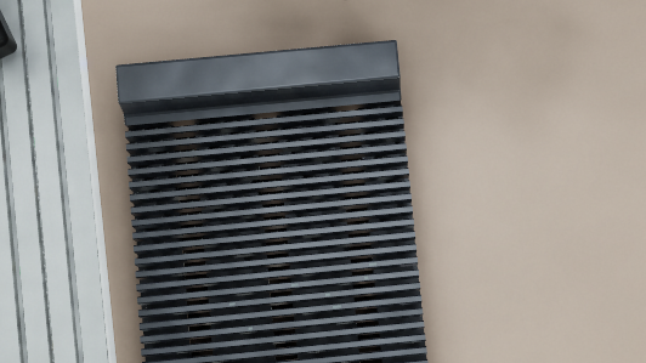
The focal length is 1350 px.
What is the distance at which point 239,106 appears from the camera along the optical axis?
0.87 m

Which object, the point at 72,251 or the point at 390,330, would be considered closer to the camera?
the point at 390,330

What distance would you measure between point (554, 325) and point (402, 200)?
129 millimetres

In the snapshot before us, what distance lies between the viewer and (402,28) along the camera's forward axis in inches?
35.38

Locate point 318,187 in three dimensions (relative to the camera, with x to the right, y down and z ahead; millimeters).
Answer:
(-3, 4, 875)

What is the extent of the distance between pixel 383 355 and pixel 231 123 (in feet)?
0.58

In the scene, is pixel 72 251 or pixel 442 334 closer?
pixel 442 334

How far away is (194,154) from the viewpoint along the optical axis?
868mm

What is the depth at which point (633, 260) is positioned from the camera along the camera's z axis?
873 millimetres

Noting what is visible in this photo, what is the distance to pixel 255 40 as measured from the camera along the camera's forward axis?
2.958 ft

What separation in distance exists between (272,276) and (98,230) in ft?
0.40

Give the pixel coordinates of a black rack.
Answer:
(228,117)

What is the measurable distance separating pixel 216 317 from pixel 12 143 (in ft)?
0.88

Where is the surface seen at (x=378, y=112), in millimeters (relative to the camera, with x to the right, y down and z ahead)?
(35, -44, 867)

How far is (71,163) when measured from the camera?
1028 millimetres

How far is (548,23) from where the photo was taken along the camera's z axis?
0.90 m

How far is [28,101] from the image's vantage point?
3.411 feet
